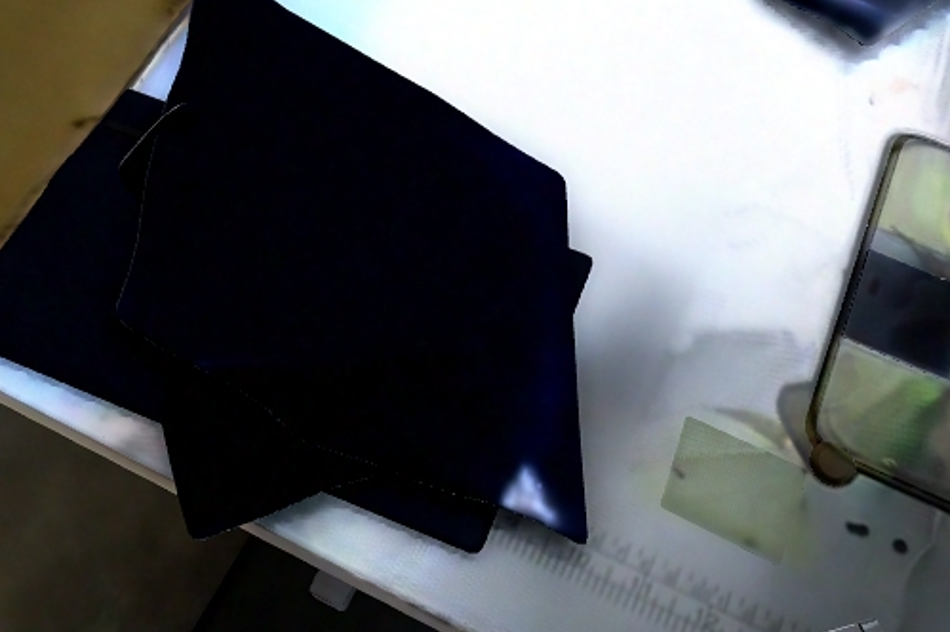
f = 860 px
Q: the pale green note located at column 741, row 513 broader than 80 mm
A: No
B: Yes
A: A
